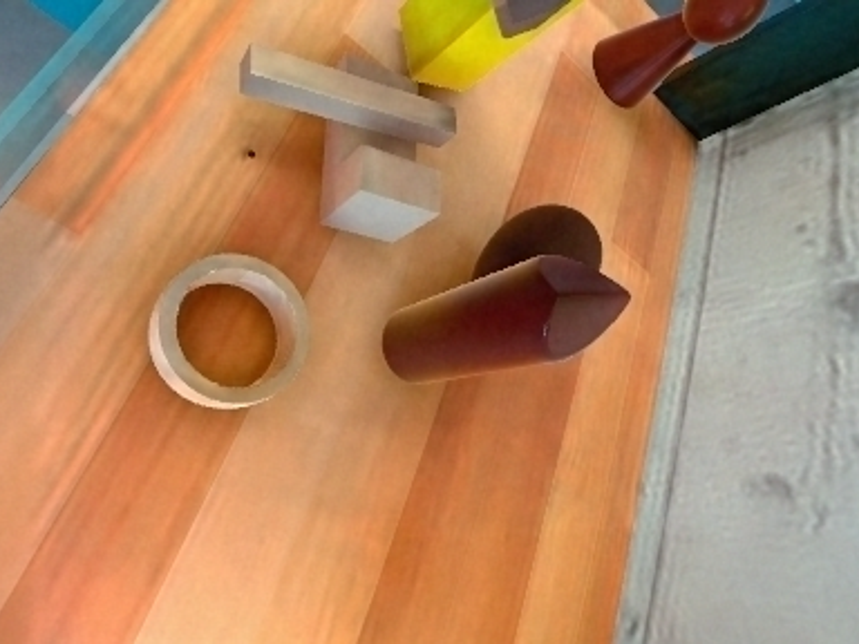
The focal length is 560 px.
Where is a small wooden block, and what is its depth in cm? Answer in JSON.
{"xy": [372, 175], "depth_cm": 16.1}
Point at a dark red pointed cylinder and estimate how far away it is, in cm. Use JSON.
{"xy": [464, 327], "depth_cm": 14.8}
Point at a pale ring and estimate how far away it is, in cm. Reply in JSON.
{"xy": [294, 345], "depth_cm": 15.3}
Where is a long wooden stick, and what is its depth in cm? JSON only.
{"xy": [325, 92], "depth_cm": 16.2}
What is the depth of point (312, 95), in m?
0.161
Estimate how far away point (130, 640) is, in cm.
13.5
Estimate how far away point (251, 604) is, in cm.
15.0
